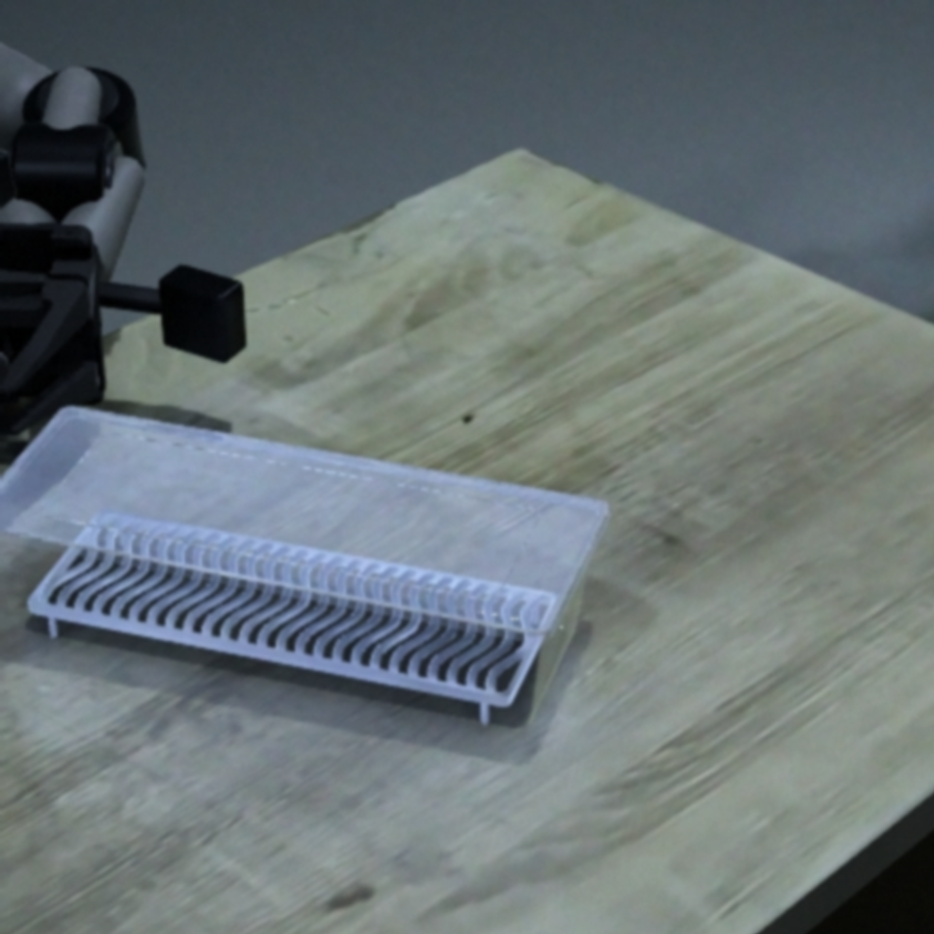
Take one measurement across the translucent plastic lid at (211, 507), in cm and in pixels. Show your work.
Physical size ≈ 28.6 cm
Endpoints: (5, 471), (583, 574)
Apparent size = √((583 - 5)² + (574 - 471)²) = 587 px
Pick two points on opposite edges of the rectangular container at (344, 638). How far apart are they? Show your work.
Physical size ≈ 26.9 cm
Endpoints: (17, 624), (566, 648)
Apparent size = √((566 - 17)² + (648 - 624)²) = 550 px
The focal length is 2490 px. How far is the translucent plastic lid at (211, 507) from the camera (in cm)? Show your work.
Distance = focal length × physical size / apparent size = 2490 × 28.6 / 587 = 121.3 cm
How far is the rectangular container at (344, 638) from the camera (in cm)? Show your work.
Distance = focal length × physical size / apparent size = 2490 × 26.9 / 550 = 121.8 cm
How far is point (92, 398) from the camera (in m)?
1.308
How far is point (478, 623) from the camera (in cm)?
110.2
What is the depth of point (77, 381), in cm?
128.9
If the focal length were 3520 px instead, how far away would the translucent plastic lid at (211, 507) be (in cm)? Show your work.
Distance = focal length × physical size / apparent size = 3520 × 28.6 / 587 = 171.5 cm
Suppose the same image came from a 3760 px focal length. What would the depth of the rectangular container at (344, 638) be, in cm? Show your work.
Distance = focal length × physical size / apparent size = 3760 × 26.9 / 550 = 183.9 cm
